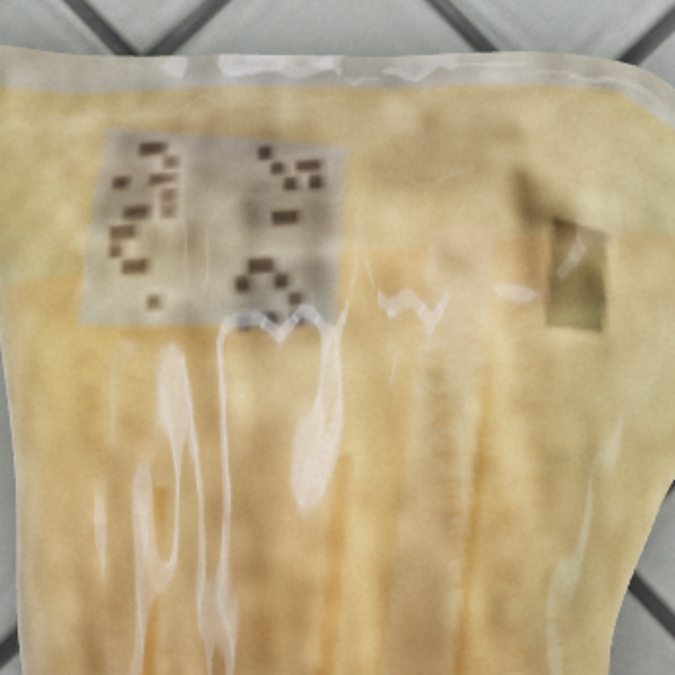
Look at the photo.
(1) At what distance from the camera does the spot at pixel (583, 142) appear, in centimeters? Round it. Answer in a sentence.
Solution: Seen from the camera, the spot at pixel (583, 142) lies at a depth of 14 cm.
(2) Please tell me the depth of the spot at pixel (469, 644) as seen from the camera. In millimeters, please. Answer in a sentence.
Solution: The spot at pixel (469, 644) lies at roughly 128 mm from the camera.
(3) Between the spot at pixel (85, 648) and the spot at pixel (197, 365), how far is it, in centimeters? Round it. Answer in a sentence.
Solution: The vector from the spot at pixel (197, 365) to the spot at pixel (85, 648) has a length of 3 cm.
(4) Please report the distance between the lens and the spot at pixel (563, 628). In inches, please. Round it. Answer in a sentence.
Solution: The estimated depth of the spot at pixel (563, 628) from the camera is 5 in.
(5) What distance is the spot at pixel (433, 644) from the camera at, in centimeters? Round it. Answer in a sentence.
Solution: Relative to the camera, the spot at pixel (433, 644) sits at a depth of 13 cm.
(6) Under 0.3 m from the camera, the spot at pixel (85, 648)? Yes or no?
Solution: Yes.
